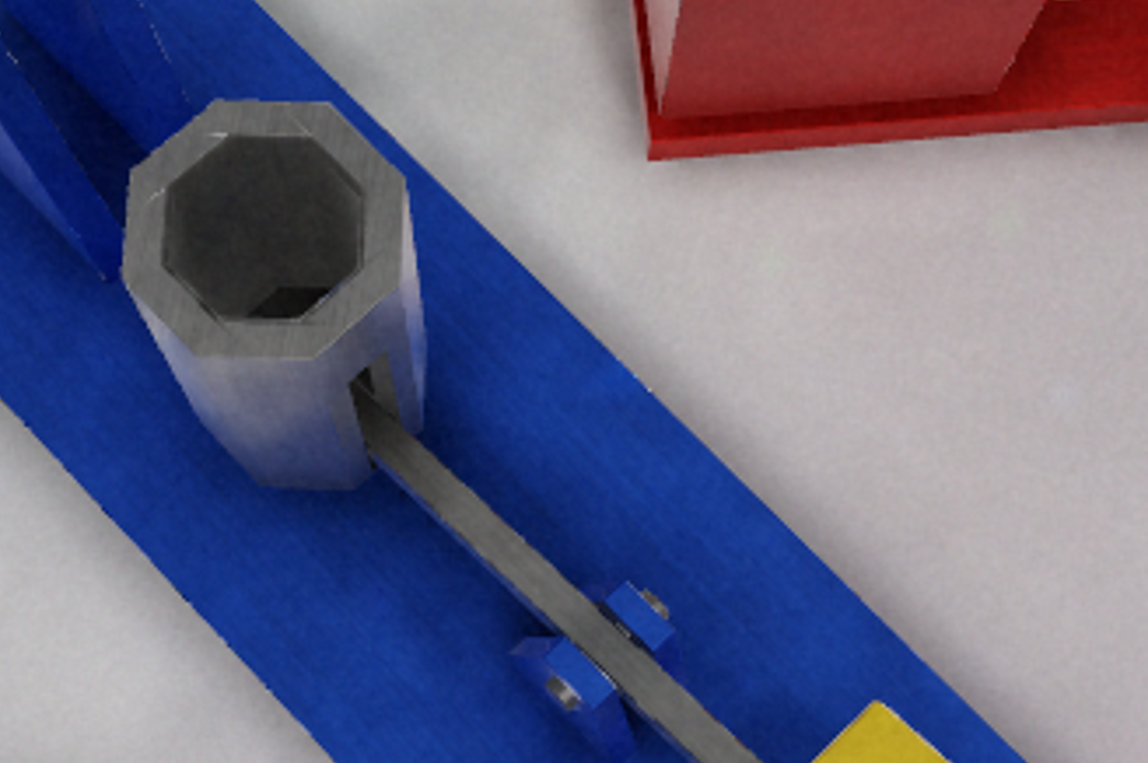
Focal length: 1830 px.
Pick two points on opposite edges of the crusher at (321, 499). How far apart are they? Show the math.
Actual size: about 7.6 cm
Opposite edges: (203, 619), (538, 280)
Size in pixels = sqrt((538 - 203)^2 + (619 - 280)^2) = 477 px
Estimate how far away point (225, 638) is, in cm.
28.1
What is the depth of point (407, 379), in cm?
26.3
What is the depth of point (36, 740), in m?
0.29
